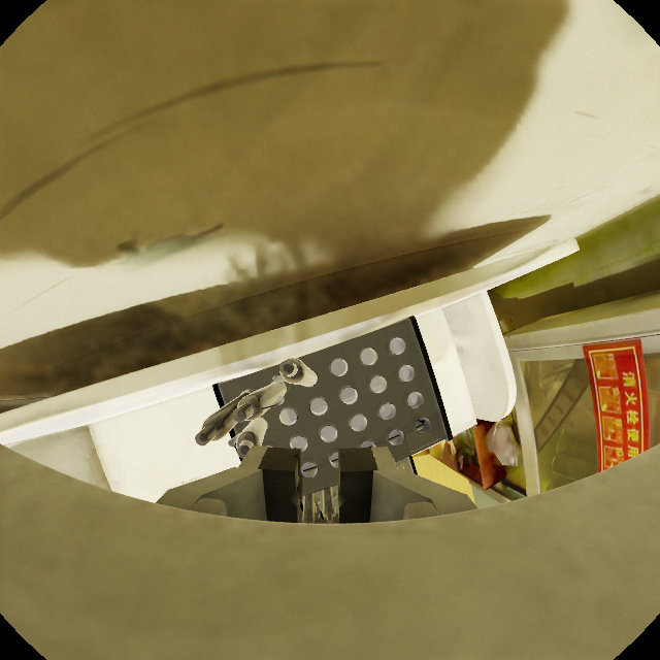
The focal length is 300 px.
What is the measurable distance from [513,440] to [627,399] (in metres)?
0.653

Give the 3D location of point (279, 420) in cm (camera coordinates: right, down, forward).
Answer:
(-3.2, 5.7, 18.2)

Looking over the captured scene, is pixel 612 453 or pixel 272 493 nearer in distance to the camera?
pixel 272 493

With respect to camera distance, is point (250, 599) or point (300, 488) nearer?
point (250, 599)

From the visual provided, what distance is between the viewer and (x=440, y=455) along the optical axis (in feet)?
3.818

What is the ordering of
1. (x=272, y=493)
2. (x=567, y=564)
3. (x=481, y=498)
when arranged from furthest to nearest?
(x=481, y=498), (x=272, y=493), (x=567, y=564)

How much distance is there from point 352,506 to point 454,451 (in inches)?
52.08

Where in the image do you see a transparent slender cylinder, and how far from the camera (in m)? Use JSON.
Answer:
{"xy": [292, 370], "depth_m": 0.099}

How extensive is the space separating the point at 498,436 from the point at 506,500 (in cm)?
48.0

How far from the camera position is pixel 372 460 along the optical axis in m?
0.073

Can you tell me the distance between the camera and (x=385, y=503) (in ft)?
0.204

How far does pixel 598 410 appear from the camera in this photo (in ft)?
1.321

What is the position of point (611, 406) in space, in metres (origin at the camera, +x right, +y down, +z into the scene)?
(0.523, 0.143, 0.370)

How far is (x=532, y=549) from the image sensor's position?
2.3 centimetres

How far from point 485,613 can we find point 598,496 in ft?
0.096

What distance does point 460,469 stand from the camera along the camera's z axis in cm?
116.1

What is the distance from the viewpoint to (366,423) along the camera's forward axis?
187mm

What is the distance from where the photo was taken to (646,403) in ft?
0.944
